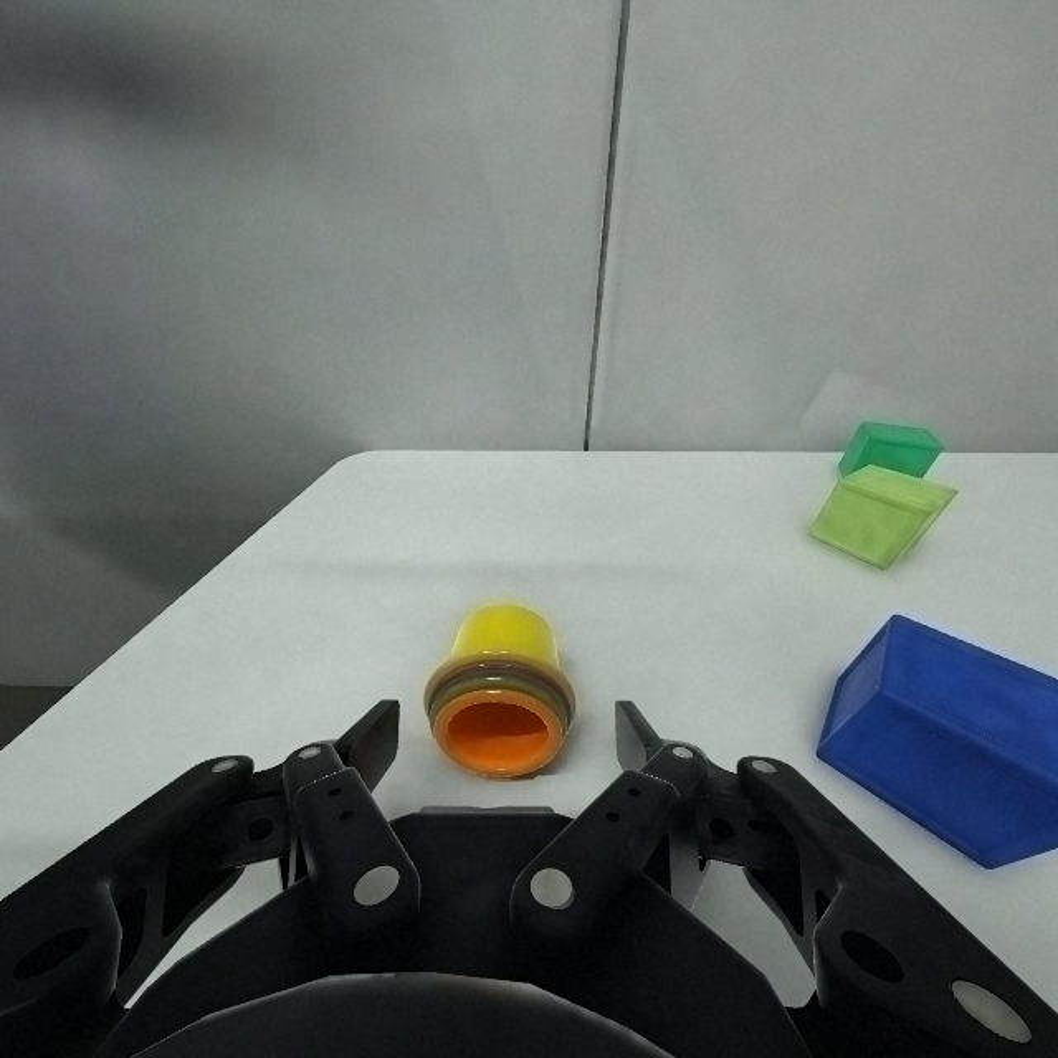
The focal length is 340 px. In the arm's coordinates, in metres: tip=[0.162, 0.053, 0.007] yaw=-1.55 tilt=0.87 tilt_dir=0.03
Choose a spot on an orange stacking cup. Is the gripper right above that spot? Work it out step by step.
Orange stacking cup: at (505, 724)
Going straight down, the gripper lands at: (509, 729)
Error right in the picture ≈ -0.002 m
Error up in the picture ≈ 0.002 m
Picture right, in the arm's axes = (cos(yaw), sin(yaw)) = (cos(-1.55), sin(-1.55)) = (0.021, -1.000)
Picture up, in the arm's axes = (-sin(yaw), cos(yaw)) = (1.000, 0.021)
Move = error right × picture right + error up × picture up = -0.002 × (0.021, -1.000) + 0.002 × (1.000, 0.021) = (0.002, 0.002) m
Goal = tip + move = (0.162, 0.053) + (0.002, 0.002) = (0.164, 0.055) m
Length of the move = √(0.002² + 0.002²) = 0.003 m
Lined up (within 0.02 m)? 0.003 < 0.02, so yes
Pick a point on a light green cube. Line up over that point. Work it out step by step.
Light green cube: at (885, 506)
Going straight down, the gripper lands at: (509, 729)
Error right in the picture ≈ 0.265 m
Error up in the picture ≈ 0.136 m
Picture right, in the arm's axes = (cos(yaw), sin(yaw)) = (cos(-1.55), sin(-1.55)) = (0.021, -1.000)
Picture up, in the arm's axes = (-sin(yaw), cos(yaw)) = (1.000, 0.021)
Move = error right × picture right + error up × picture up = 0.265 × (0.021, -1.000) + 0.136 × (1.000, 0.021) = (0.142, -0.262) m
Goal = tip + move = (0.162, 0.053) + (0.142, -0.262) = (0.304, -0.209) m
Length of the move = √(0.142² + (-0.262)²) = 0.298 m
Lined up before moving (within 0.02 m)? 0.298 ≥ 0.02, so no
